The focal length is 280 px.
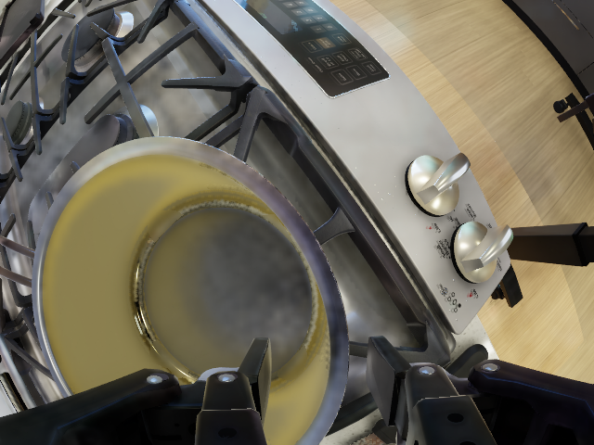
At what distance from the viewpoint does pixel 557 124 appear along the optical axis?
1047mm

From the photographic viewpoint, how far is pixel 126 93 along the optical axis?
22.7 cm

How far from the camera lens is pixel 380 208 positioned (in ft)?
0.680

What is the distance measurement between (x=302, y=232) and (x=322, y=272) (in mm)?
15

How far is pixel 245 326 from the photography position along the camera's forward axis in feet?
0.629

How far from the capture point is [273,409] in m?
0.149

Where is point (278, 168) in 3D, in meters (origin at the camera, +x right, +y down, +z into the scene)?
(-0.017, -0.052, 0.265)

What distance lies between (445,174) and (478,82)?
1416mm

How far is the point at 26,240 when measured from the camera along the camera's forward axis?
324 millimetres

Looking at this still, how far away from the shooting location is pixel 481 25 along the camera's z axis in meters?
1.129

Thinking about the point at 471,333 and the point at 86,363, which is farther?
the point at 471,333

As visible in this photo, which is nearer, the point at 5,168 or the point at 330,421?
the point at 330,421

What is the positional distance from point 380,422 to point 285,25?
0.407 m

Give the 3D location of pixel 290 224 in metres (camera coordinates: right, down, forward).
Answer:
(-0.002, 0.001, 0.095)

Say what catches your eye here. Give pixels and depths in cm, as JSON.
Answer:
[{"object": "stove grates", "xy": [378, 251], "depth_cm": 19.4}, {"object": "range knob", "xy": [421, 180], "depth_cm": 20.5}, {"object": "black stove grate", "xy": [238, 81], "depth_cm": 21.4}]

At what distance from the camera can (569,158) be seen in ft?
3.370

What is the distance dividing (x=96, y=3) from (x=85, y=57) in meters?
0.158

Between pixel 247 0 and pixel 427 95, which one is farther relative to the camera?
pixel 427 95
